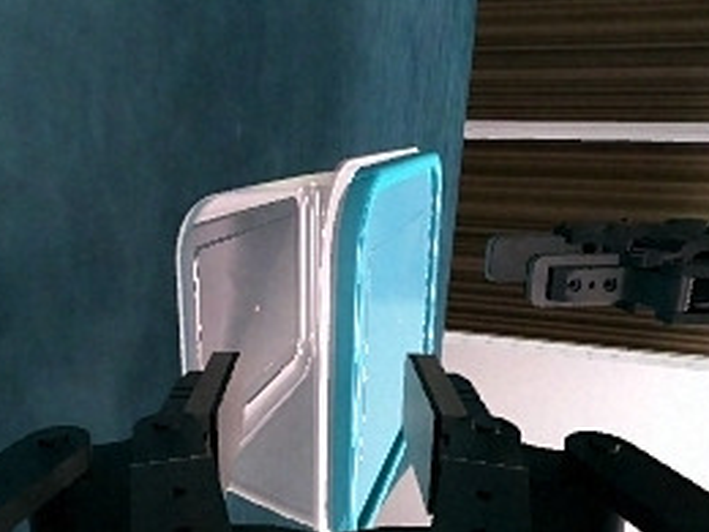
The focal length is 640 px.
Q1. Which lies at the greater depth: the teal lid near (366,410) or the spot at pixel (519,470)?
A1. The teal lid near (366,410)

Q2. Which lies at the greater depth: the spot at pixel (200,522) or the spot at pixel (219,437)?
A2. The spot at pixel (219,437)

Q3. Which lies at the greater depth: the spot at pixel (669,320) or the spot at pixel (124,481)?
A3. The spot at pixel (669,320)

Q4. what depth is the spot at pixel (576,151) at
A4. 1442 millimeters

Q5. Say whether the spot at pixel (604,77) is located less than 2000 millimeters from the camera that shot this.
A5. Yes

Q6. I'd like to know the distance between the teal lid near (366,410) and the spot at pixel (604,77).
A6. 1274 millimeters

